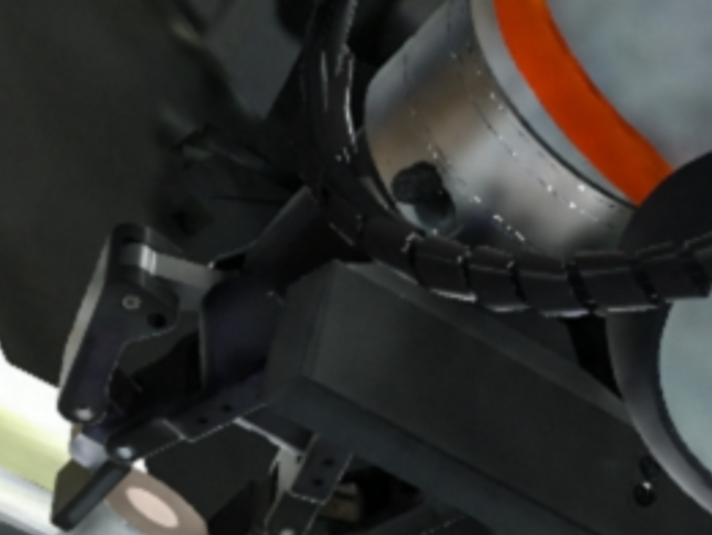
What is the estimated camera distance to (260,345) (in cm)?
84.1

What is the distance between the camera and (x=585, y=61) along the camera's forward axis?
0.744 meters

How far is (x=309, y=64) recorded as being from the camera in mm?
676

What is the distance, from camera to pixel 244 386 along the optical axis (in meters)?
0.844

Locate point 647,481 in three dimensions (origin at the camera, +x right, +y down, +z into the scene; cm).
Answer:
(7.6, 5.5, 77.2)

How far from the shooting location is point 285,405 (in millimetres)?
735

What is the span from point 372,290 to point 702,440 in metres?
0.115

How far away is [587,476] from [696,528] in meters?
0.036

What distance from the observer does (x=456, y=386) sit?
74.7 cm

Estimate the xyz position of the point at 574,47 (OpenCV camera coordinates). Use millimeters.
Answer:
(54, -55, 745)

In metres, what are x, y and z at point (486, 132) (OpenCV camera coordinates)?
(0.033, -0.034, 0.759)

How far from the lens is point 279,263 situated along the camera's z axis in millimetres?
820

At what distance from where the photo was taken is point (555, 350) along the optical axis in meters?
0.787

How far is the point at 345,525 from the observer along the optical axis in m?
0.893
